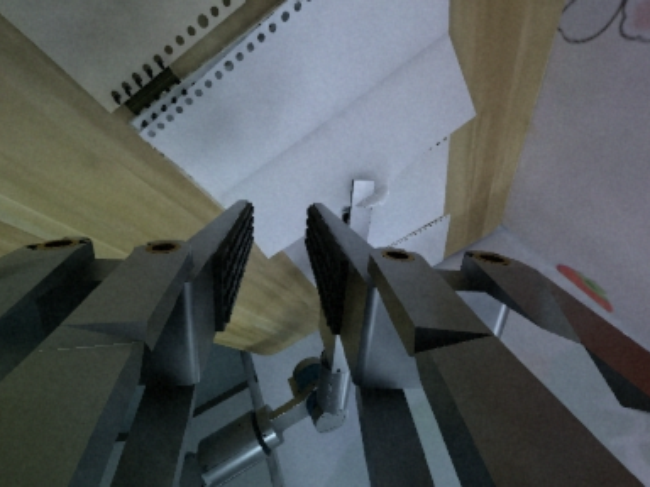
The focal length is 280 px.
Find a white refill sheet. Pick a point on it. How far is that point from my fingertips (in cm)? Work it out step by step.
Where the fingertips would meet: at (279, 224), depth ≈ 13.3 cm
White refill sheet: at (341, 63), depth ≈ 22.2 cm
Ahead = object depth - fingertip depth = 22.2 - 13.3 = 8.9 cm
Right of the fingertips ≈ 4.6 cm
Down from the fingertips ≈ -13.5 cm
Distance = sqrt(ahead^2 + right^2 + down^2) = sqrt(8.9^2 + 4.6^2 + (-13.5)^2) = 16.8 cm
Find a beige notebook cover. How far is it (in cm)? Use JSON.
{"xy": [80, 43], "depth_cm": 16.7}
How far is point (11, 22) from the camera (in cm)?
15.4
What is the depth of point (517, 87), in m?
0.319
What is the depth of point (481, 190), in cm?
45.9
